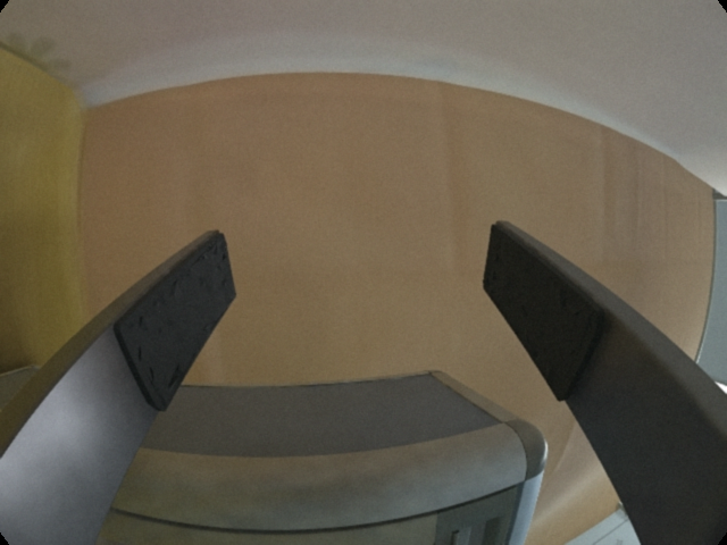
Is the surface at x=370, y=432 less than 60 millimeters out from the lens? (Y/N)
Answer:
N
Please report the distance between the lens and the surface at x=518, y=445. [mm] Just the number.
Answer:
76
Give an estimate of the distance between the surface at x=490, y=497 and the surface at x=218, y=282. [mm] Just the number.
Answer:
104
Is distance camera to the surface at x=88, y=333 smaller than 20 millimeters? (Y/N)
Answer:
N
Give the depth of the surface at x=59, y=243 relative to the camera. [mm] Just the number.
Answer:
160
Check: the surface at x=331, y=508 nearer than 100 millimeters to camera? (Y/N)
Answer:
Y
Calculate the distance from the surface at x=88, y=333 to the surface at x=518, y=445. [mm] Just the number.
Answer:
111
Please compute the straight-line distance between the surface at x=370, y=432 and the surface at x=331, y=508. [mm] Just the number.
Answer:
33
